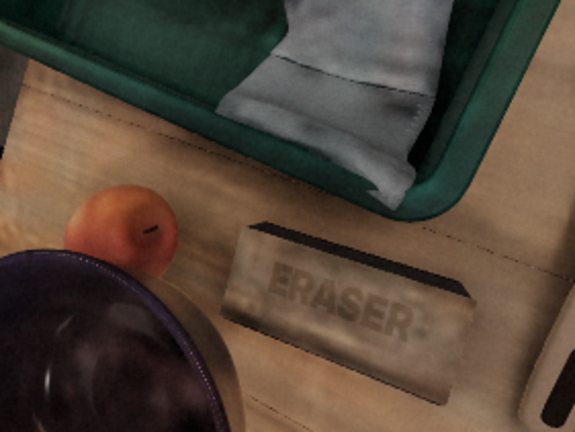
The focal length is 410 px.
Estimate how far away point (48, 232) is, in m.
0.344
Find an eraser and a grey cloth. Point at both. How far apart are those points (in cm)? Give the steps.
Eraser: at (273, 295), depth ≈ 23.6 cm
Grey cloth: at (316, 91), depth ≈ 24.3 cm
Difference in the image plane ≈ 12.2 cm
Depth difference = 24.3 - 23.6 = 0.7 cm
Total distance = sqrt(difference in the image plane^2 + depth difference^2) = sqrt(12.2^2 + 0.7^2) = 12.2 cm
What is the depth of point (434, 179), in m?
0.176
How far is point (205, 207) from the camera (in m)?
0.297
